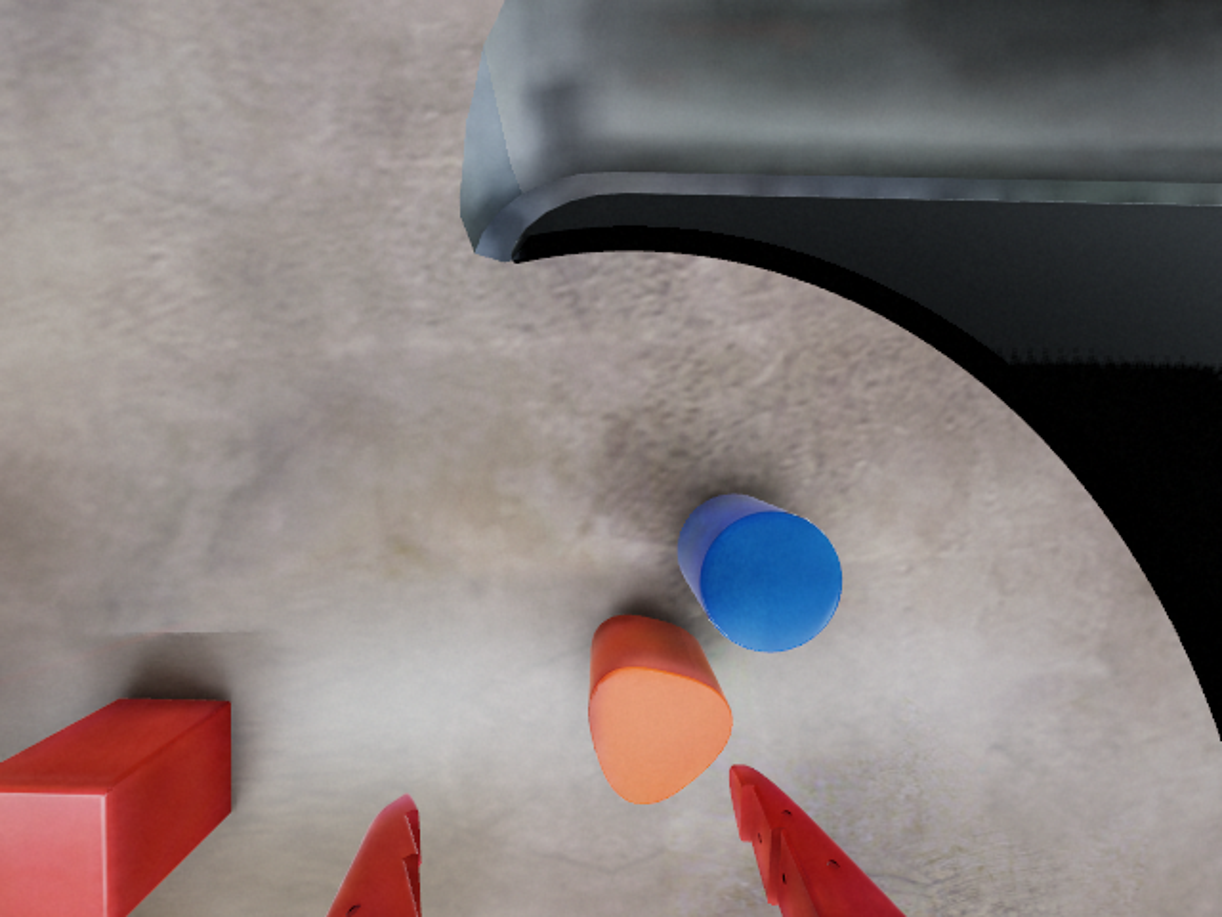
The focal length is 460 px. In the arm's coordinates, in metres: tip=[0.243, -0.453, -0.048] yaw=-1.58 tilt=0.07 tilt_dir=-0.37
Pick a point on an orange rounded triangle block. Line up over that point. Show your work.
Orange rounded triangle block: at (642, 682)
Where the gripper would land: (638, 711)
Gap right in the picture ≈ 0.001 m
Gap up in the picture ≈ 0.007 m
Picture right, in the arm's axes = (cos(yaw), sin(yaw)) = (cos(-1.58), sin(-1.58)) = (-0.009, -1.000)
Picture up, in the arm's axes = (-sin(yaw), cos(yaw)) = (1.000, -0.009)
Move = gap right × picture right + gap up × picture up = 0.001 × (-0.009, -1.000) + 0.007 × (1.000, -0.009) = (0.007, -0.001) m
Goal = tip + move = (0.243, -0.453) + (0.007, -0.001) = (0.250, -0.454) m
Length of the move = √(0.007² + (-0.001)²) = 0.007 m
Lined up before the move (within 0.02 m)? 0.007 < 0.02, so yes
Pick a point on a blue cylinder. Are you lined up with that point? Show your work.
Blue cylinder: at (747, 581)
Where the gripper would land: (638, 711)
Gap right in the picture ≈ 0.028 m
Gap up in the picture ≈ 0.033 m
Picture right, in the arm's axes = (cos(yaw), sin(yaw)) = (cos(-1.58), sin(-1.58)) = (-0.009, -1.000)
Picture up, in the arm's axes = (-sin(yaw), cos(yaw)) = (1.000, -0.009)
Move = gap right × picture right + gap up × picture up = 0.028 × (-0.009, -1.000) + 0.033 × (1.000, -0.009) = (0.033, -0.028) m
Goal = tip + move = (0.243, -0.453) + (0.033, -0.028) = (0.276, -0.481) m
Length of the move = √(0.033² + (-0.028)²) = 0.043 m
Lined up (within 0.02 m)? 0.043 ≥ 0.02, so no
